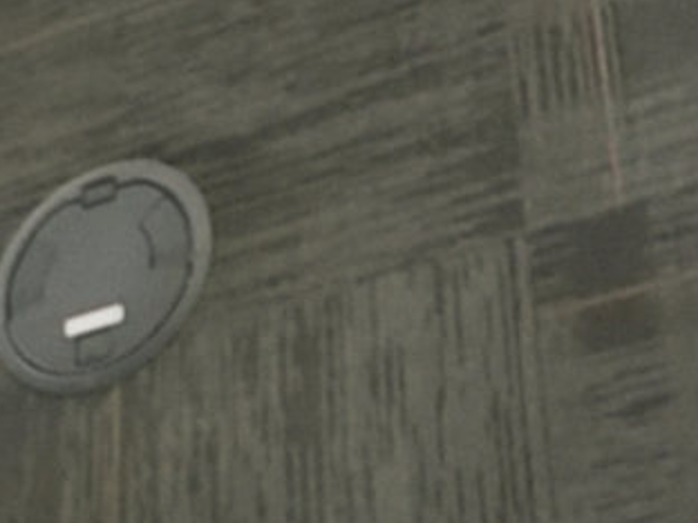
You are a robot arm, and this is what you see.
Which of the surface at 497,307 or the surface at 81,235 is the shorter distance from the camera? surface at 497,307
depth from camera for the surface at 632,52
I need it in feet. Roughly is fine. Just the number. 5
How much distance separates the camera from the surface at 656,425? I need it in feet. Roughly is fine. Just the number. 5
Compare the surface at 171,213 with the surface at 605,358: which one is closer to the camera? surface at 605,358
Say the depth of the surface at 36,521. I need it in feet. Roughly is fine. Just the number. 6
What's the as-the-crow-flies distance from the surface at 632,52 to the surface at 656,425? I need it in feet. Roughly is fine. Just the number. 1
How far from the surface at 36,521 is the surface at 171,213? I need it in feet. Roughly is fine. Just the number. 1
